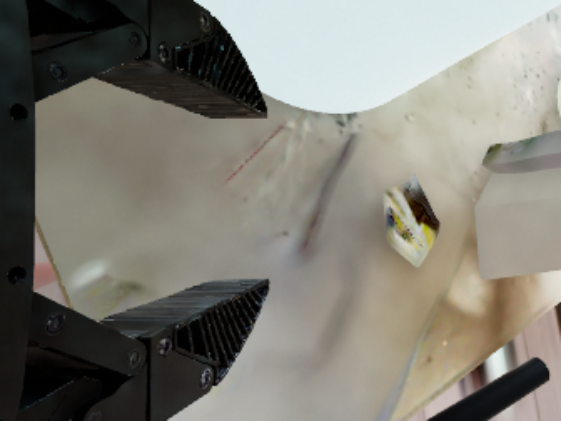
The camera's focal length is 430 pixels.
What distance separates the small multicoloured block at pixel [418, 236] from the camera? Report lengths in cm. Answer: 26.4 cm.
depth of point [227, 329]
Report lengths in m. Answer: 0.163 m.
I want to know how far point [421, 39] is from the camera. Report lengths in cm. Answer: 15.9 cm.
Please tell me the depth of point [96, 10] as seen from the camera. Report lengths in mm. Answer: 116 mm.
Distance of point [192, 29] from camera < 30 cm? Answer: Yes.
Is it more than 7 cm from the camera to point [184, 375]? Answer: Yes.
